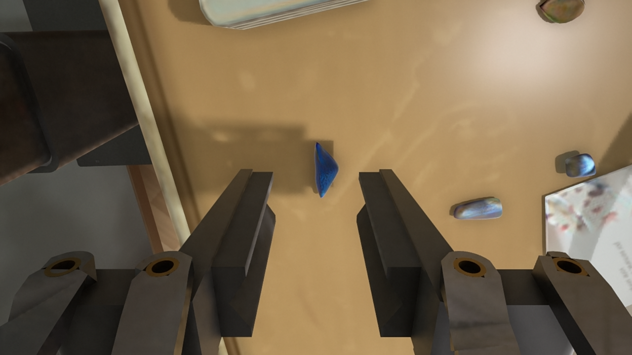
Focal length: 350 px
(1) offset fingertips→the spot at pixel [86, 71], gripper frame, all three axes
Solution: Left 276 mm, up 11 mm and forward 317 mm
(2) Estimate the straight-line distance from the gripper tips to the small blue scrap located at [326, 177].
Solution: ~27 mm
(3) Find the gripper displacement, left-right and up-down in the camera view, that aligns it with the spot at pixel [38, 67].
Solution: Left 277 mm and up 23 mm
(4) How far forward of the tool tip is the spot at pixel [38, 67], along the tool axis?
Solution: ~245 mm
